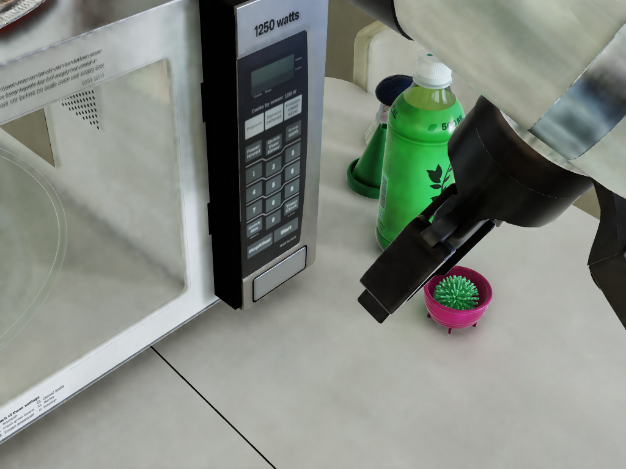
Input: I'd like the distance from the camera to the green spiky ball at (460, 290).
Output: 726 millimetres
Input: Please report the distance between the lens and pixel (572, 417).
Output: 671 millimetres
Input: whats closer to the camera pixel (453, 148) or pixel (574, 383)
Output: pixel (453, 148)
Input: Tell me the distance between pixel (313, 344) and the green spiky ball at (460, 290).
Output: 134 millimetres
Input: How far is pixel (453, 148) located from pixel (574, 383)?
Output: 329 millimetres
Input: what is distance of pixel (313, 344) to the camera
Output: 721 millimetres
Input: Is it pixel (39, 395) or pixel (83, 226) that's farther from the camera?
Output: pixel (83, 226)
